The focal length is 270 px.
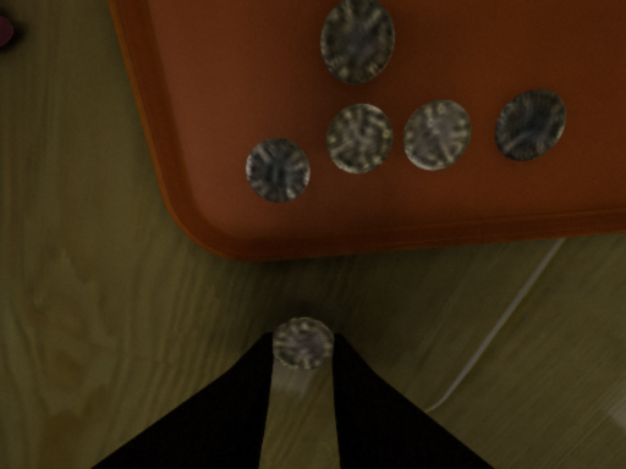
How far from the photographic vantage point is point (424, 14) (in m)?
0.09

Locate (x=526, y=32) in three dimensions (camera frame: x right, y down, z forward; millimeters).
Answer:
(73, -70, 93)

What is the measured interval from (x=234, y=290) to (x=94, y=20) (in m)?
0.11

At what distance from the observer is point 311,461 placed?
0.564 ft

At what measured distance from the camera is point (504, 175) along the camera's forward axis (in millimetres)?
109

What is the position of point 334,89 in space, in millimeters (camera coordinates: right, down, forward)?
(8, -53, 98)

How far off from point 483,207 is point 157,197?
138 millimetres

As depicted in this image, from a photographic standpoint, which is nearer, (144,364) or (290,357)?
(290,357)

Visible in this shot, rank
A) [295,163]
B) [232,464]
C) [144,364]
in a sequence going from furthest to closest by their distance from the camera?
[144,364], [295,163], [232,464]

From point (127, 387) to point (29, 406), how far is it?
6.1cm

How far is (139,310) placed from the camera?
0.13 metres

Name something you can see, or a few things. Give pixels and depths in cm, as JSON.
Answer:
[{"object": "coin", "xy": [292, 345], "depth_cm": 10.6}]

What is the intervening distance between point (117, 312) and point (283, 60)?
0.450 ft

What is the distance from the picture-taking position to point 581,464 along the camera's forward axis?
0.572ft

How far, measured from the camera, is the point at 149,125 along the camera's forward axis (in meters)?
0.10

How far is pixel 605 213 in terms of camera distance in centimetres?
11.3

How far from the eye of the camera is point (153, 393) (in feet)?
0.50

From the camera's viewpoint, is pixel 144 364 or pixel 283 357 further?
pixel 144 364
